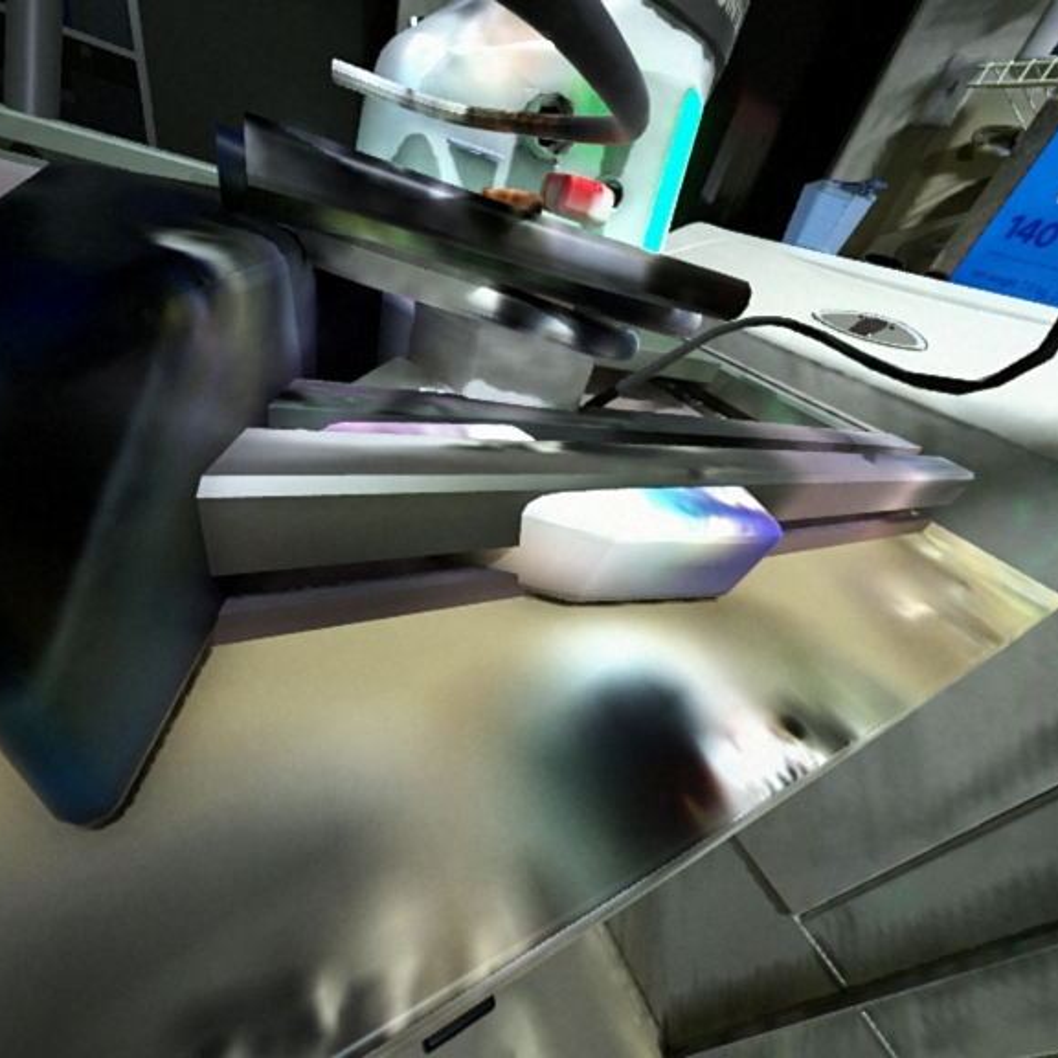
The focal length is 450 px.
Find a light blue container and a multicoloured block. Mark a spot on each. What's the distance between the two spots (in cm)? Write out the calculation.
Light blue container: pixel (845, 202), depth ~ 50.6 cm
Multicoloured block: pixel (651, 528), depth ~ 9.0 cm
Difference across the image ~ 50.7 cm
Depth difference = 50.6 - 9.0 = 41.6 cm
Distance = sqrt(difference across the image**2 + depth difference**2) = sqrt(50.7**2 + 41.6**2) = 65.6 cm
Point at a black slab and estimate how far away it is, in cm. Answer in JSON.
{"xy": [118, 342], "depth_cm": 3.9}
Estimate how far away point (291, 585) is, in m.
0.08
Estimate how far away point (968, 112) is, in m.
0.90
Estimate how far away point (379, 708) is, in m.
0.07
